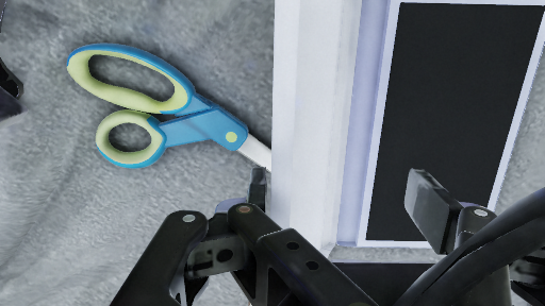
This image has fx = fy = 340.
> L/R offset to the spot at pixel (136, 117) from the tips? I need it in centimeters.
left: 12.4
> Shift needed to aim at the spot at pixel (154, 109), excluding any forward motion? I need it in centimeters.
left: 11.1 / up: 1.8
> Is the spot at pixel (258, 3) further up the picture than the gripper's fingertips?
yes
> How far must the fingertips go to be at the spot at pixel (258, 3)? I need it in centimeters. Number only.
12.6
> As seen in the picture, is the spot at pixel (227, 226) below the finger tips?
yes
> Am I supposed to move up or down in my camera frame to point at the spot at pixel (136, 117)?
up
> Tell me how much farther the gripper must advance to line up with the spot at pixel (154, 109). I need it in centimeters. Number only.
7.1
